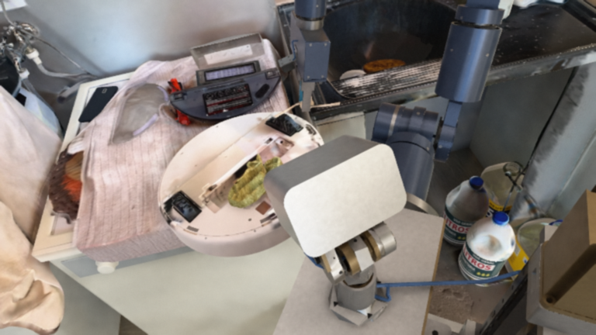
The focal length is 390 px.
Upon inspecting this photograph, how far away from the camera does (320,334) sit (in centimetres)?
45.4

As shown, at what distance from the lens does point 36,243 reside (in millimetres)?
826

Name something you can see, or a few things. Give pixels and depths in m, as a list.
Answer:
- clear grey dustbin cover [234,49]: 1.111 m
- white bleach bottle [486,247]: 1.353 m
- robot vacuum water tank [262,82]: 1.014 m

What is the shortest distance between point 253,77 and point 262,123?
0.748ft

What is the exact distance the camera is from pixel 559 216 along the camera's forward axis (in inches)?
55.34

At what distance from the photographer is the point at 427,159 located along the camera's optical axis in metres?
0.69

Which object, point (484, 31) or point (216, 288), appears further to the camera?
point (216, 288)

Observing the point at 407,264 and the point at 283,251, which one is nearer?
the point at 407,264

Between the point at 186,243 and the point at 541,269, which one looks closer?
the point at 541,269

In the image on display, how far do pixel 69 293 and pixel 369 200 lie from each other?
1.31m

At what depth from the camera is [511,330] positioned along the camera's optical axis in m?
0.50

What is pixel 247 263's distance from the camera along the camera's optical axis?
39.79 inches

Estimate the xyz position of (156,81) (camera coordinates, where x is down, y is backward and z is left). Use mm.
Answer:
(-258, -1150, 422)

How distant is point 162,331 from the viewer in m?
1.23

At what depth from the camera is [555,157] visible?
3.938 ft

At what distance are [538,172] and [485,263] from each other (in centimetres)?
37.1

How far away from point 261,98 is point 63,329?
0.96 metres

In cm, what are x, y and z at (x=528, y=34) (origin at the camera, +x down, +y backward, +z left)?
(-34.6, -100.2, -59.8)
